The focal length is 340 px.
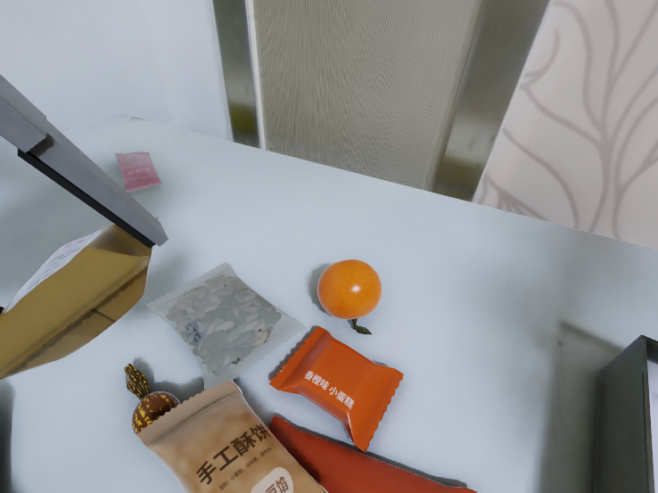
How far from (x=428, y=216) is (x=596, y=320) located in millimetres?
166

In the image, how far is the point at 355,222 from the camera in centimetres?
34.4

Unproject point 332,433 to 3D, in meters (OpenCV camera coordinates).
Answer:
(0.002, 0.107, 0.194)

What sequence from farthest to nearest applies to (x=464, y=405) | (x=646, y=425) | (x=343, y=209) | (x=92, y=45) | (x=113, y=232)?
(x=92, y=45)
(x=343, y=209)
(x=464, y=405)
(x=646, y=425)
(x=113, y=232)

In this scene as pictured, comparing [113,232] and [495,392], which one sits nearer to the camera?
[113,232]

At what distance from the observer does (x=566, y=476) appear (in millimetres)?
183

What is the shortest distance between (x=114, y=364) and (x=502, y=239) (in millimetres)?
341

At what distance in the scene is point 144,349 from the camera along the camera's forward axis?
0.747 feet

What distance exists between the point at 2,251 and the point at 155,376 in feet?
0.655

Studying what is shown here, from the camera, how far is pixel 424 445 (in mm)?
191

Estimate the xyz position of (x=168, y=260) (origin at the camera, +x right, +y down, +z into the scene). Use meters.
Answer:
(-0.137, 0.012, 0.290)

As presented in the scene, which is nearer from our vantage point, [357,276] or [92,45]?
[357,276]

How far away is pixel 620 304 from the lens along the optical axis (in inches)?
10.97

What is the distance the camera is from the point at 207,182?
1.266ft

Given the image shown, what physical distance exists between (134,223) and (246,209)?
241mm

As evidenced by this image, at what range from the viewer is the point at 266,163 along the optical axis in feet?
1.394

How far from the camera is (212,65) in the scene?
22.87 inches

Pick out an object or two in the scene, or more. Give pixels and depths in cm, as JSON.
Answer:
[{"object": "tan cake packet", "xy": [208, 433], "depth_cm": 14.8}, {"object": "orange snack packet", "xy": [316, 367], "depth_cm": 20.1}, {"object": "orange mandarin", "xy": [342, 286], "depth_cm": 22.4}]
